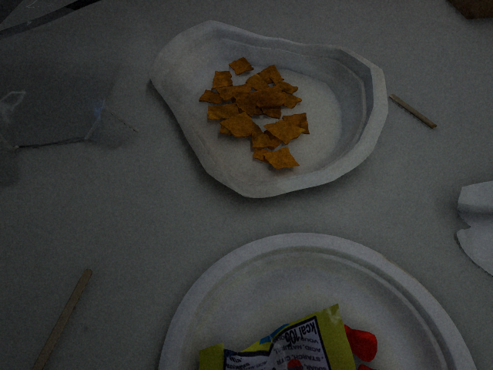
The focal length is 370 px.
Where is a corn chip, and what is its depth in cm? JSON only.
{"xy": [284, 87], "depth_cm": 32.9}
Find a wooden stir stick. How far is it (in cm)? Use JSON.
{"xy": [71, 302], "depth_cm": 21.2}
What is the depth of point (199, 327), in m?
0.190
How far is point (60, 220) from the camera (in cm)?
25.0
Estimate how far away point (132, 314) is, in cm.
20.9
